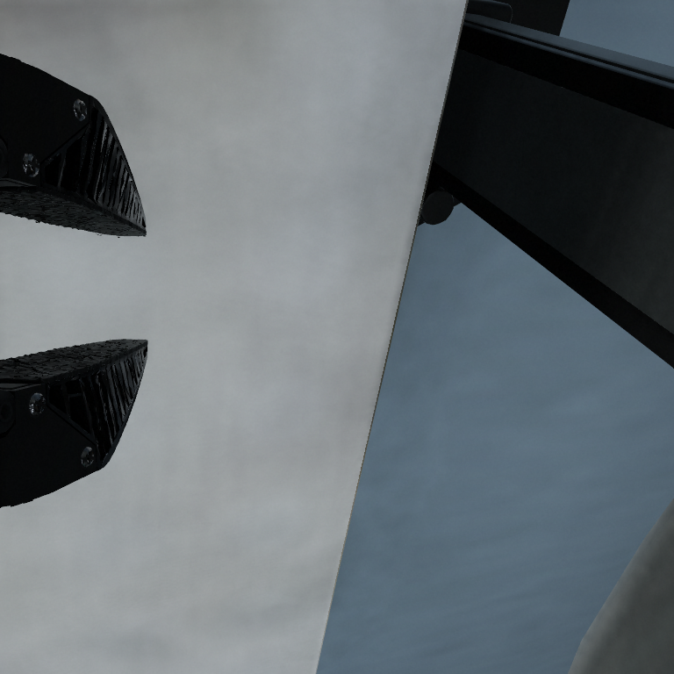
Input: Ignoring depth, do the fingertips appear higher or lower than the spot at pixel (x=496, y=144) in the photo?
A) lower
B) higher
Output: A) lower
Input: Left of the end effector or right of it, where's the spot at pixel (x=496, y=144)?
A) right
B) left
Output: A) right
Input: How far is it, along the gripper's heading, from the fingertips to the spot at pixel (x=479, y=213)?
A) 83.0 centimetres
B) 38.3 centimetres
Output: B) 38.3 centimetres
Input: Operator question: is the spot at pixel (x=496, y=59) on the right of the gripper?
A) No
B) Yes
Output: B) Yes
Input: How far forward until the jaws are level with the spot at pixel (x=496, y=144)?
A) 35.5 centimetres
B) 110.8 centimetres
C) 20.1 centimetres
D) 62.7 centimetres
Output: A) 35.5 centimetres
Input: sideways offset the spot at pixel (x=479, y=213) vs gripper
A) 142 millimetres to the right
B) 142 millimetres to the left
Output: A) 142 millimetres to the right
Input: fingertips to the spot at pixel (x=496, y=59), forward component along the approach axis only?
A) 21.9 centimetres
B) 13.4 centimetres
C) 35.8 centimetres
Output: C) 35.8 centimetres
